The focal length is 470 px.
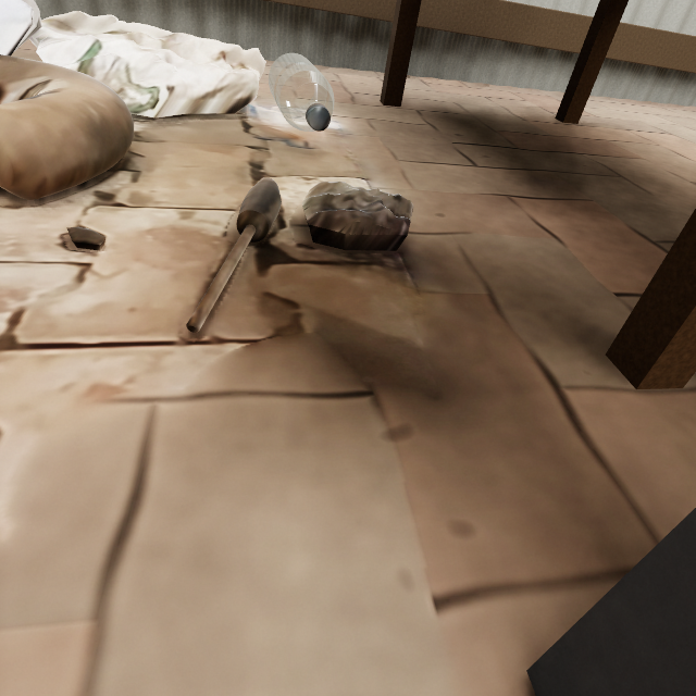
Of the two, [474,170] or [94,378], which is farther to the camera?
[474,170]

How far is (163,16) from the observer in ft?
3.61

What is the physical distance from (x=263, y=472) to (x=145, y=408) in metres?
0.07

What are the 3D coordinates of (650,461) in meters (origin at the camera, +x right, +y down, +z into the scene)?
(0.162, 0.061, 0.251)

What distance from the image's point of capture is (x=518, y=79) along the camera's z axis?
129.3 cm

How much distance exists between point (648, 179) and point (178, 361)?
2.423ft

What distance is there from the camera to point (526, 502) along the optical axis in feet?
0.72

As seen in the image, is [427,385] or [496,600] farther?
[427,385]

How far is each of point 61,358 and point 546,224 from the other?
468 mm

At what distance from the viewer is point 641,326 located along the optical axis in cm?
29.5

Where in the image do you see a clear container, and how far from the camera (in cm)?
(291,96), 62.2 cm

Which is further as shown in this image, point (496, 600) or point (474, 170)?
point (474, 170)

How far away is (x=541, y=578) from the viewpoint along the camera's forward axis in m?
0.19

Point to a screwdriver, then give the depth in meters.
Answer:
(269, 197), 0.408 meters

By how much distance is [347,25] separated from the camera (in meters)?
1.16

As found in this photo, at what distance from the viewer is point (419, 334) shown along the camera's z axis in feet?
1.04

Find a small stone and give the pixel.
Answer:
(87,239)

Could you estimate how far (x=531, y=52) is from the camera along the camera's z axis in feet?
4.10

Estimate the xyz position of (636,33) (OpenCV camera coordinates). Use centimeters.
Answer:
(74.4, -81.1, 120.8)

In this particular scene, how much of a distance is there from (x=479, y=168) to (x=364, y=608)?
608mm
